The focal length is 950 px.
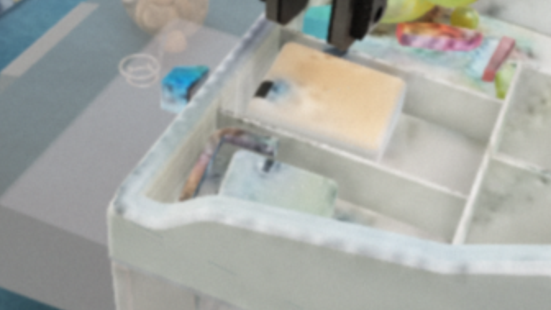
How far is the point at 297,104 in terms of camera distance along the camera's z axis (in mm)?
354

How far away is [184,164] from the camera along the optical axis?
333 mm

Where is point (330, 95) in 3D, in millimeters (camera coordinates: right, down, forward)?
(21, -22, 359)

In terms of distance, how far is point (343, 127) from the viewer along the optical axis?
1.138ft

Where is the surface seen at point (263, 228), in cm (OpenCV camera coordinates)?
(-0.3, 2.2, 28.1)

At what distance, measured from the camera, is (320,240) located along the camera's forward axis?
27.4 cm

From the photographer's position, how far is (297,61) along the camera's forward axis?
0.373 metres

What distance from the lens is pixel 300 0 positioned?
35.4 cm

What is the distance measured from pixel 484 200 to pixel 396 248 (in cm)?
6.4

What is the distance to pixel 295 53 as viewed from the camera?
377 mm

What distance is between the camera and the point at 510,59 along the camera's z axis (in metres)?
0.419

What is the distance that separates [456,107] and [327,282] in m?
0.120

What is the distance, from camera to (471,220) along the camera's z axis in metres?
0.326

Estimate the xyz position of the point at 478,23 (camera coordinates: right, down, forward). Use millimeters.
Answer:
(93, -60, 427)
